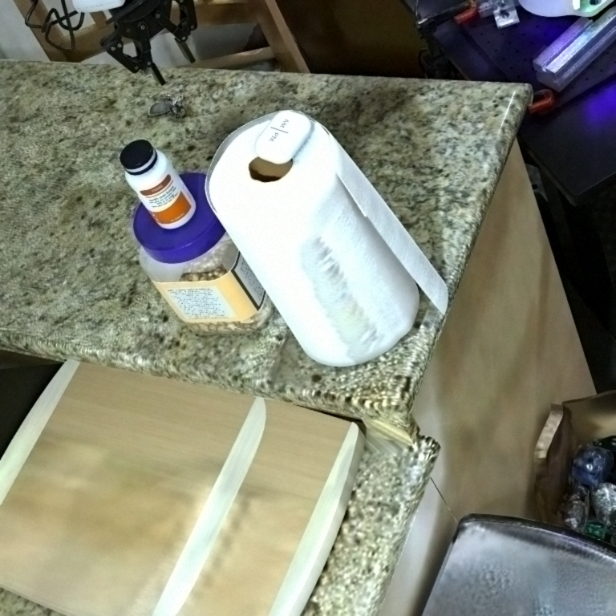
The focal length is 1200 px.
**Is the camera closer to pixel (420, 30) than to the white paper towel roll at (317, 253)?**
no

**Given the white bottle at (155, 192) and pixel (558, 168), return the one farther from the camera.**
pixel (558, 168)

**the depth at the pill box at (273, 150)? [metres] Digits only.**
1.19

